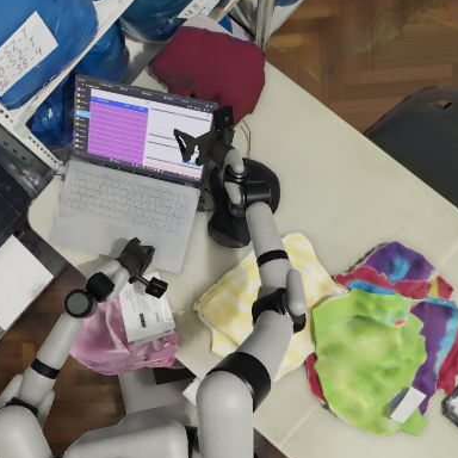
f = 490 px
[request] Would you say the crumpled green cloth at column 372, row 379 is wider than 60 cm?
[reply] No.
